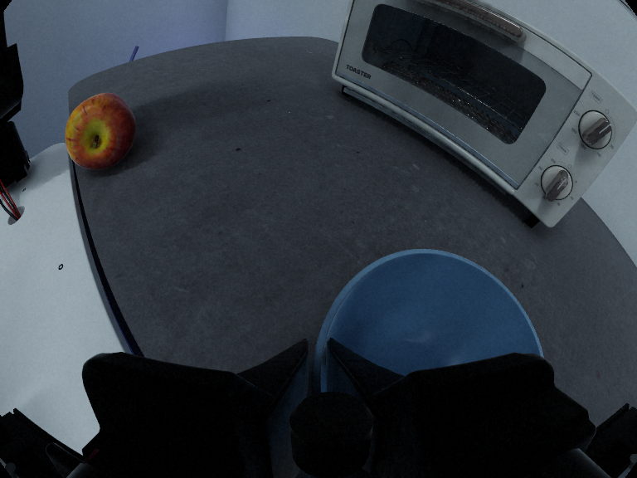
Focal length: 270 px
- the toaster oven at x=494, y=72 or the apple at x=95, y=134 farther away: toaster oven
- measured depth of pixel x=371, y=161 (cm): 26
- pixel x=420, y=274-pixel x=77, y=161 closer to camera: pixel x=420, y=274
